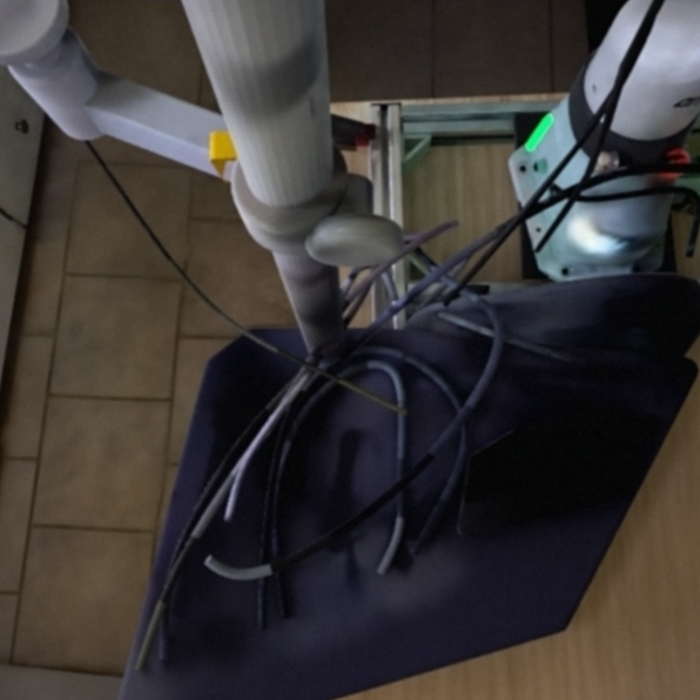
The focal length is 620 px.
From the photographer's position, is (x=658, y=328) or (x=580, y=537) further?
(x=658, y=328)

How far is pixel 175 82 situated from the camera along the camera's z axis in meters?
1.666

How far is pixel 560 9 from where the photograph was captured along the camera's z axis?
1.690 metres

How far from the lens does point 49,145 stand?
5.370ft

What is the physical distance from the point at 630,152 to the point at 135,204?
4.292 ft

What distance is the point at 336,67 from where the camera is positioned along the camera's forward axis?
5.472ft

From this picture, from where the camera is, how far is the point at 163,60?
66.13 inches

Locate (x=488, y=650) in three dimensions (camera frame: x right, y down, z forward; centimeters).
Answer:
(13.2, 28.9, 60.0)

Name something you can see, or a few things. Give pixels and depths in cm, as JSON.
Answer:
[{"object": "dark navy bag", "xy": [670, 304], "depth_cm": 67.0}, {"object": "cord", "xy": [396, 490], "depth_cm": 57.9}, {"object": "flat black box", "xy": [503, 480], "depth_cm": 60.8}]

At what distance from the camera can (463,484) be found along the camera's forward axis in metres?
0.629

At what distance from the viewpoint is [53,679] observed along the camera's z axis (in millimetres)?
1267

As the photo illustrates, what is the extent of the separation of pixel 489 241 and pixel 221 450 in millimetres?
343

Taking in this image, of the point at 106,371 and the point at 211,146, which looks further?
the point at 106,371

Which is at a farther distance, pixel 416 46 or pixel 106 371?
pixel 416 46

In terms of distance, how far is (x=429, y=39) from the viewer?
1680mm

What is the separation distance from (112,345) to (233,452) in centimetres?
109.0

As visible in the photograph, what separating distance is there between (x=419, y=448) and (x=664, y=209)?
35.5 centimetres

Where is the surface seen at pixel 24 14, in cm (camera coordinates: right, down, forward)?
(-13.0, -13.4, 24.2)
